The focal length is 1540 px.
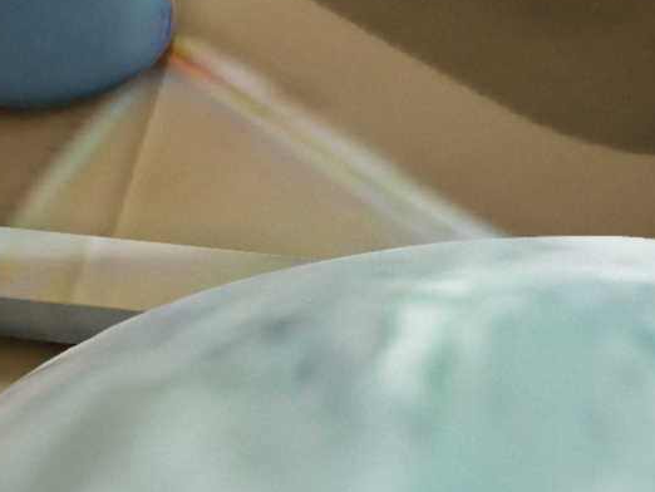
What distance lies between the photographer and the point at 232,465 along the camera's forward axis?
0.632ft

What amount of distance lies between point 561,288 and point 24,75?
19.9 cm

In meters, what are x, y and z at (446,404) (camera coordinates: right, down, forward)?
(0.015, 0.020, 0.197)

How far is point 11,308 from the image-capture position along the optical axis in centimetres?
31.8

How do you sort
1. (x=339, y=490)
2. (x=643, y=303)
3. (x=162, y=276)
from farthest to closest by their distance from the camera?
1. (x=162, y=276)
2. (x=643, y=303)
3. (x=339, y=490)

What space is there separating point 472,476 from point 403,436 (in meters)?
0.011

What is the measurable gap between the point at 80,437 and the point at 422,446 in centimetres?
4.7

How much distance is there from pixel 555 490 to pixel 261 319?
0.193ft

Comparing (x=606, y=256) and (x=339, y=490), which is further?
(x=606, y=256)

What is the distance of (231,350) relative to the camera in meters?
0.215

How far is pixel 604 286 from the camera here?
22.0cm

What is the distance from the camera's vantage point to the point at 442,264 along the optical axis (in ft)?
0.781

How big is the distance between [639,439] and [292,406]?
0.045m

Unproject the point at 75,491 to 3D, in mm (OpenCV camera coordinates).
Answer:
(-32, 31, 196)

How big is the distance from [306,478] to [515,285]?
0.166 ft

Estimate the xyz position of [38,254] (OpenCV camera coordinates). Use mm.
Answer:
(-62, 2, 327)

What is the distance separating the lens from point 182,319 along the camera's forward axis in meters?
0.235

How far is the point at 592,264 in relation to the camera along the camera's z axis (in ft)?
0.764

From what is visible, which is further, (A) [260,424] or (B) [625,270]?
(B) [625,270]

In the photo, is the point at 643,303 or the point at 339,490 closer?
the point at 339,490

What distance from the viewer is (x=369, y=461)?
0.190 metres

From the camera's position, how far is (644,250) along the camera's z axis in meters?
0.241

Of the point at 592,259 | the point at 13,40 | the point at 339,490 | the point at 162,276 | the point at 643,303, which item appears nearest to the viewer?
the point at 339,490
